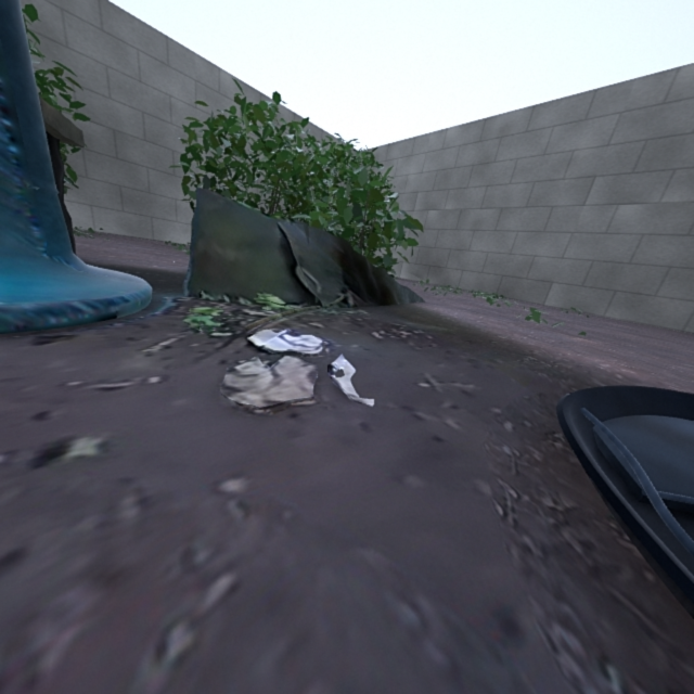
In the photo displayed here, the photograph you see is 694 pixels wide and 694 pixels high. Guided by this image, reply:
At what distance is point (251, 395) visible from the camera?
0.587ft

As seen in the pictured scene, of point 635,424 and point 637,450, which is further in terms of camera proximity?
point 635,424

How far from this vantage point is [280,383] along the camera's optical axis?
0.197 metres

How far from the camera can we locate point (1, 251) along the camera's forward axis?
9.24 inches

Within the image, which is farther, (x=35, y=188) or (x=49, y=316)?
(x=35, y=188)

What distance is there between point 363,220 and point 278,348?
990mm

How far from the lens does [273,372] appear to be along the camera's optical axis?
210mm

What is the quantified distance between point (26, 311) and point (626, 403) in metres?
0.578

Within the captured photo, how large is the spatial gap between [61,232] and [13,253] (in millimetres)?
51

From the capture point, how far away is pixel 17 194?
23.8cm

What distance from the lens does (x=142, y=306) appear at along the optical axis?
311 mm

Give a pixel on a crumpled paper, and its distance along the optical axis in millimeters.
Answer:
[257, 388], 188 millimeters

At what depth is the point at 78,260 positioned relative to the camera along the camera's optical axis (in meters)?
0.299

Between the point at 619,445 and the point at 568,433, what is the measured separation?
0.090 ft

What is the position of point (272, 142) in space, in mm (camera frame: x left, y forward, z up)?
(378, 1279, 1039)

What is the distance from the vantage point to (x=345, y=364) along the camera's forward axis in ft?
0.844

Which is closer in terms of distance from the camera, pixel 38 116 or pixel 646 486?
pixel 646 486

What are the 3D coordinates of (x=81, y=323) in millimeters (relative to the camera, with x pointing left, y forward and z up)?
(255, 241, 22)
